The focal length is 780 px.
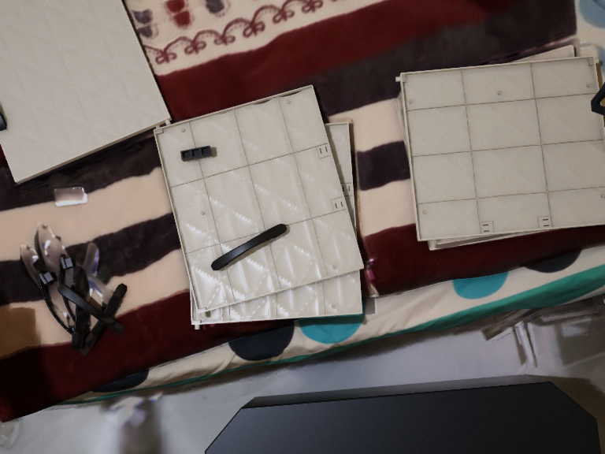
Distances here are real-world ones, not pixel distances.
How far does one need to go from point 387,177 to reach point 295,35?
25.1 centimetres

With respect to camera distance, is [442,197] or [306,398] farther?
[306,398]

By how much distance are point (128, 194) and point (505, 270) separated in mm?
558

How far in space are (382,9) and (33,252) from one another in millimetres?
624

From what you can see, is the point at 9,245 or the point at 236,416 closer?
the point at 9,245

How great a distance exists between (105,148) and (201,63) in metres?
0.189

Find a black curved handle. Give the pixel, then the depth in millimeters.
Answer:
[217, 265], 1092 millimeters

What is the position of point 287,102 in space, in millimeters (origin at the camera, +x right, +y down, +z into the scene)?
(-22, -182, 1136)

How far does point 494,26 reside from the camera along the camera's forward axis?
3.760 ft

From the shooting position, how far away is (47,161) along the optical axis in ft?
3.691

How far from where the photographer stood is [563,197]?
1094 millimetres

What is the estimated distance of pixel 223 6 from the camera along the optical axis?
1.162m

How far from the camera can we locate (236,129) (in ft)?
3.736

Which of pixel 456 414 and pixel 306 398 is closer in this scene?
pixel 456 414

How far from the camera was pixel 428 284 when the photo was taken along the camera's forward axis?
1.133m

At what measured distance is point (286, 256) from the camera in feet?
3.622

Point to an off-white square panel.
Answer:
[547,166]

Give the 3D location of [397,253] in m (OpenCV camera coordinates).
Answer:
(0.136, 0.038, 1.114)

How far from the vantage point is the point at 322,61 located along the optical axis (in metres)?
1.142
